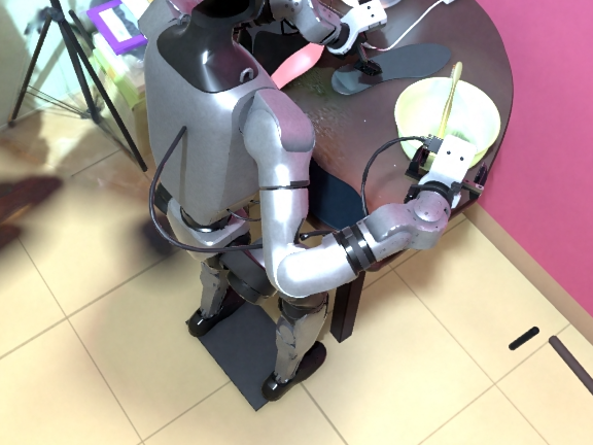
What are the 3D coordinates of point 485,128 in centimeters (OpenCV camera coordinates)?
(35.1, -17.5, 133.4)

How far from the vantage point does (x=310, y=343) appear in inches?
66.57

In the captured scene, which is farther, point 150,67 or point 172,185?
point 172,185

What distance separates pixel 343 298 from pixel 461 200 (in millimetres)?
493

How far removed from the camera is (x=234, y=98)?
0.947m

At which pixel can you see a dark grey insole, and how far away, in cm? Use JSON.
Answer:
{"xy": [415, 66], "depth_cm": 145.5}

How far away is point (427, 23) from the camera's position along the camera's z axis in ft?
4.998

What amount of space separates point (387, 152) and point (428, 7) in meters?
0.402

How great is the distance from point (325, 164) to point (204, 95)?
428 mm

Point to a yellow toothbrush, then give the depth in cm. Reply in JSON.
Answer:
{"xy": [447, 110], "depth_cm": 132.4}

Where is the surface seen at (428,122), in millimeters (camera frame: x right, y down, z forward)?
(255, -193, 1381)

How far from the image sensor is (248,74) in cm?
96.7

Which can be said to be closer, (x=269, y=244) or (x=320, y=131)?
(x=269, y=244)

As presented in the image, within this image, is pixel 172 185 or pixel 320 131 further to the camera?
pixel 320 131

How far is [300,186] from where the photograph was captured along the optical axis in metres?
0.963

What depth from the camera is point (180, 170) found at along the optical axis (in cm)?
110.3

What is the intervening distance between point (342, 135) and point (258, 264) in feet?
0.990

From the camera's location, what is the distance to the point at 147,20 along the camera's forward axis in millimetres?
1063

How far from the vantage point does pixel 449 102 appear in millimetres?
1323
